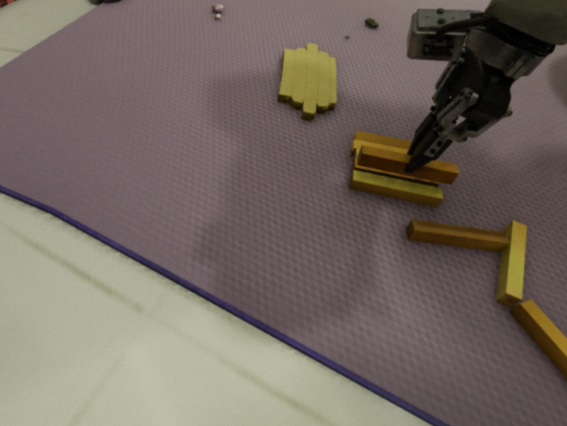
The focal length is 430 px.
Input: Now determine: the point at (339,153) or the point at (211,344), which is farther from the camera? Use a full sentence.
Output: In terms of distance to the camera, between the point at (339,153) and the point at (211,344) the larger belongs to the point at (339,153).
Input: In this picture, how far from the camera is the point at (297,69)? Use a full sentence.
Output: From the viewpoint of this photo, the point at (297,69) is 63.4 centimeters away.
Input: Is distance camera to the point at (67,287) smaller than 50 centimeters? (yes/no)
Output: Yes.
Input: How far from the camera would you say the point at (308,184) is? Use a full sentence.
Output: From the lens, the point at (308,184) is about 50.4 centimeters away.
Input: Can you estimate how far the point at (308,184) is from the point at (297,69)? Use a full sentence.
Output: Going straight from the point at (297,69) to the point at (308,184) covers 21.7 centimeters.
Input: Which is the more distant of the point at (533,244) and the point at (177,237)? Use a full sentence.
Output: In this photo, of the point at (533,244) and the point at (177,237), the more distant one is the point at (533,244).
